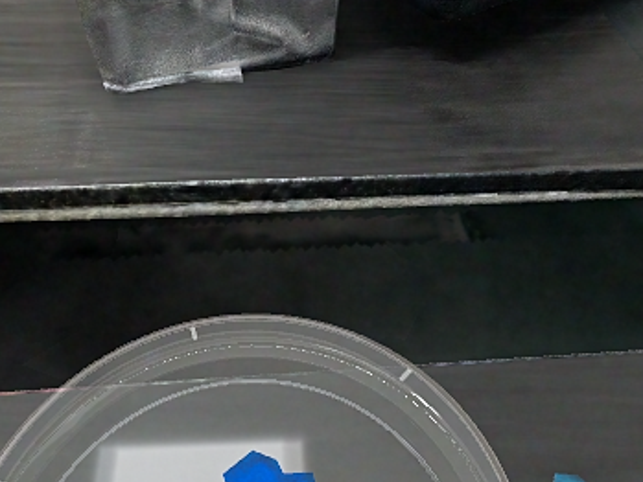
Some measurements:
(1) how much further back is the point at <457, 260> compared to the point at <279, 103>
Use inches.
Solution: 6.2
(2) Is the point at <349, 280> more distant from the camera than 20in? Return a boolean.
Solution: False
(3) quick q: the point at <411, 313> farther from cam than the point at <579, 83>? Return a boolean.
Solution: True
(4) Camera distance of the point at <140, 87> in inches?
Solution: 9.4
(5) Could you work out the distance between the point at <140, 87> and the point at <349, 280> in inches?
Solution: 7.1
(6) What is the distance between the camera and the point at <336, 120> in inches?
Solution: 9.0
